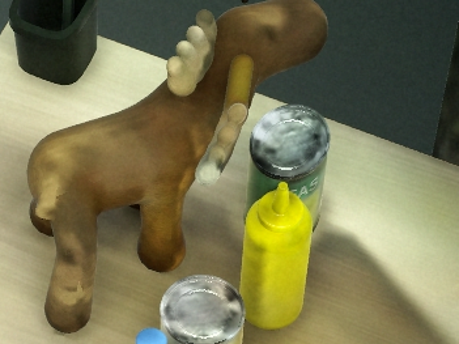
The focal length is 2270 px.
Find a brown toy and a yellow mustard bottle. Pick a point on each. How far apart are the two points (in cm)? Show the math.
Brown toy: at (103, 168), depth ≈ 123.7 cm
Yellow mustard bottle: at (276, 230), depth ≈ 120.3 cm
Difference in the image plane ≈ 9.7 cm
Depth difference = 123.7 − 120.3 = 3.4 cm
Distance = √(difference in the image plane² + depth difference²) = √(9.7² + 3.4²) = 10.3 cm
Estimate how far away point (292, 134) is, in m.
1.267
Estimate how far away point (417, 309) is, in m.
1.284
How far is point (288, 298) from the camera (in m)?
1.252
